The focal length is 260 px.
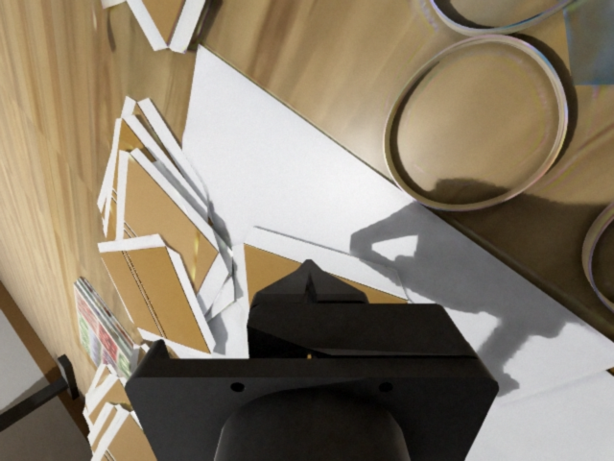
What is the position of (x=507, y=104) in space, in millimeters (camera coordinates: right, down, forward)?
(96, -60, 124)

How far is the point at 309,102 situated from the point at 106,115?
0.30 m

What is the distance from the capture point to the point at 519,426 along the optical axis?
0.17 m

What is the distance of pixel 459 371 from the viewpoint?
0.07 meters

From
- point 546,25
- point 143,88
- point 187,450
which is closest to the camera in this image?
point 187,450

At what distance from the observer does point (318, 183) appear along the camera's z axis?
192 millimetres

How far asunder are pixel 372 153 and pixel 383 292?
0.10m

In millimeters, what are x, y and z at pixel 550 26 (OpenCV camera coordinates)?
(102, -85, 109)

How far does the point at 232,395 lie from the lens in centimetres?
7.2

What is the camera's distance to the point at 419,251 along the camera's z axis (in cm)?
16.7

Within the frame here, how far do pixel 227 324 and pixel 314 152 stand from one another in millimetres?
255

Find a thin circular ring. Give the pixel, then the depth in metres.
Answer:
(459, 46), 0.121 metres

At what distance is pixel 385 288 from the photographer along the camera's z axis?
0.19 meters

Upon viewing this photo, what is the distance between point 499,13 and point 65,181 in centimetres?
65.3

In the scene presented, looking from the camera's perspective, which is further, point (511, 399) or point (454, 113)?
point (511, 399)

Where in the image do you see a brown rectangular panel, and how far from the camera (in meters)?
(136, 173), 0.298 meters

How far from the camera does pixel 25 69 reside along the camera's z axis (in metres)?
0.41

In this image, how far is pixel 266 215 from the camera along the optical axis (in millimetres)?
232

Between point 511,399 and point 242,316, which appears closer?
point 511,399

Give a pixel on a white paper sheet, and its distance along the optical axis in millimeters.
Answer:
(250, 182), 229 millimeters
